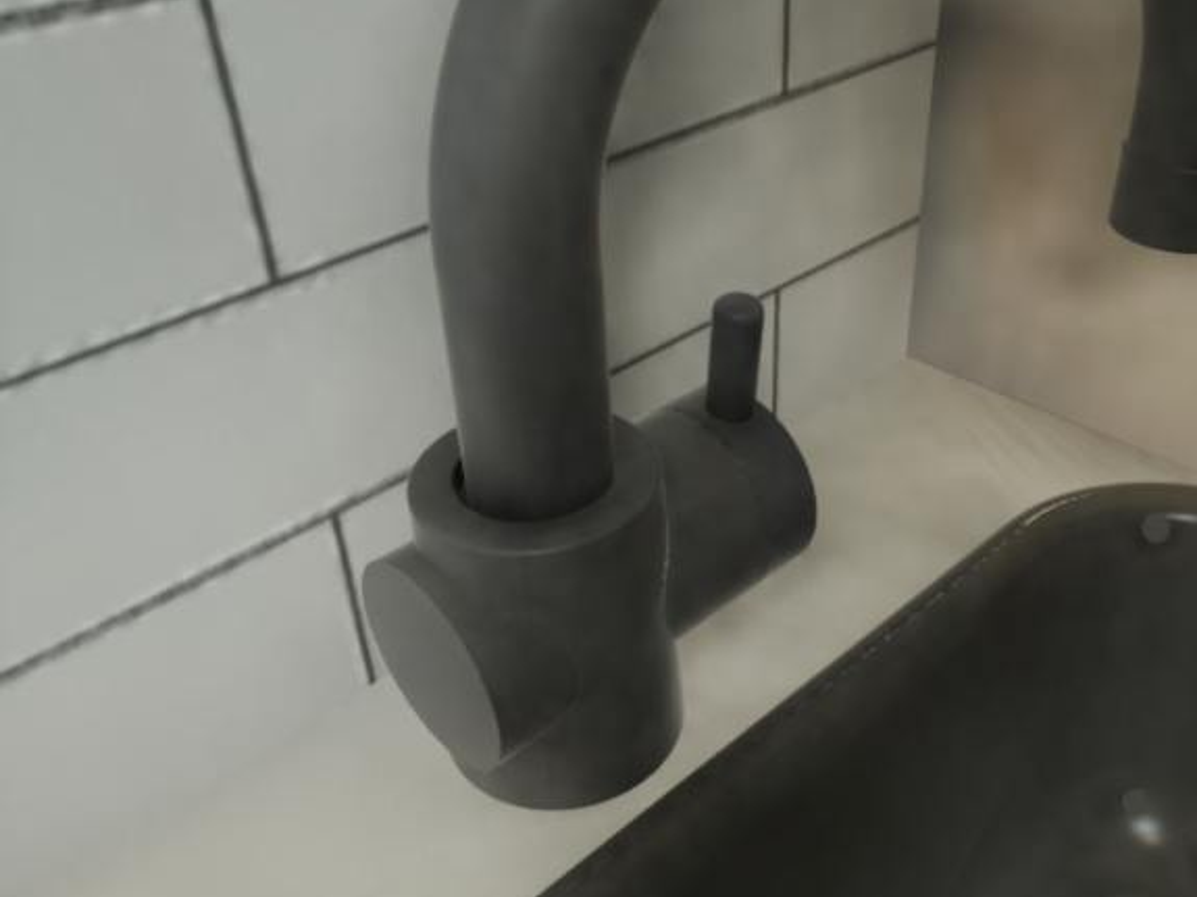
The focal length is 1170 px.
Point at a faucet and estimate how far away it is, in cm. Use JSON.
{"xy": [500, 679], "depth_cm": 14.6}
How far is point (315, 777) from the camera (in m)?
0.176
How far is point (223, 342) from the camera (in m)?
0.149
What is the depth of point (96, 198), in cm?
13.2
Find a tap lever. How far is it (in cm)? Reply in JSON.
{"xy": [787, 481], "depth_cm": 17.5}
